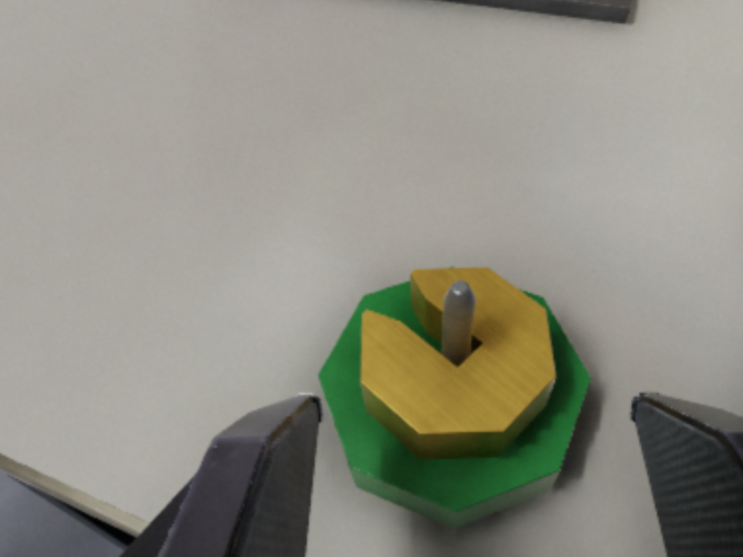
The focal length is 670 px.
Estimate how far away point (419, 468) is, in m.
0.13
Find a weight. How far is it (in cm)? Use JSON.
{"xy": [450, 411], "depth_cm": 12.0}
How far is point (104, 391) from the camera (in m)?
0.15
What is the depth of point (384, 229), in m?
0.17
